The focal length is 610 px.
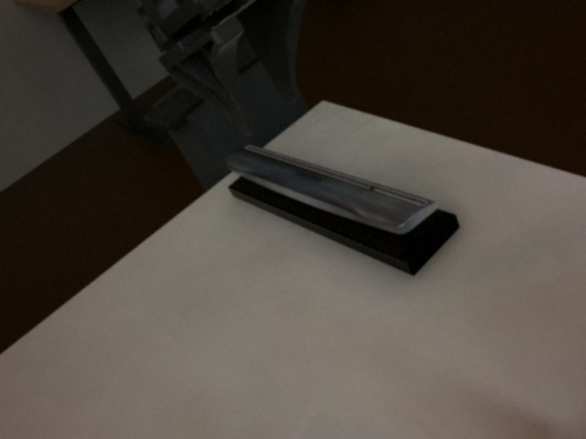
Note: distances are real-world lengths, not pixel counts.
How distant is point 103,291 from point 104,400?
14.5 centimetres

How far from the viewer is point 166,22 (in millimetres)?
417

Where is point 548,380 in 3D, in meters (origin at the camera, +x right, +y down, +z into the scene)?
(0.145, 0.091, 0.350)

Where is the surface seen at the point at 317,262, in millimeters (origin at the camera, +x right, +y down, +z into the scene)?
(20, 36, 509)

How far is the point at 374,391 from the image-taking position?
1.286 ft

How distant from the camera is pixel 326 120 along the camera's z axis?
685 millimetres

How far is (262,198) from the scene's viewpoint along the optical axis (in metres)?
0.589

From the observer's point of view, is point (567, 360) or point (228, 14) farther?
point (228, 14)

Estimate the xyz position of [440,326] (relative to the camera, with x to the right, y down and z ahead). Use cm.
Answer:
(9.8, 7.1, 40.8)

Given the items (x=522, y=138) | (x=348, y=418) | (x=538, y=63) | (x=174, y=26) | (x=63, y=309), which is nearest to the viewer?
(x=348, y=418)

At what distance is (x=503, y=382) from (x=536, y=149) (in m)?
1.468

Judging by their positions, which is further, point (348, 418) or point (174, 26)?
point (174, 26)

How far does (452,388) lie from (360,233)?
156 millimetres

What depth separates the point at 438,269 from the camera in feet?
1.470

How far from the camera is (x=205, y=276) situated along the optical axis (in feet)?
1.834

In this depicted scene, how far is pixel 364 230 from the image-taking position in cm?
49.1

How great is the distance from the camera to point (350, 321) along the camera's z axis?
0.445 meters

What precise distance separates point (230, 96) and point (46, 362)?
1.007ft

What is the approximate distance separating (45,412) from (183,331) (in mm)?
132

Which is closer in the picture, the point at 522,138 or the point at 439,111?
the point at 522,138

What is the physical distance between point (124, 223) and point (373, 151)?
6.217 ft

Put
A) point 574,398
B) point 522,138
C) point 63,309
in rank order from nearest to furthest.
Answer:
point 574,398
point 63,309
point 522,138

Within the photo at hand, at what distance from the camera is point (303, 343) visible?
448 mm
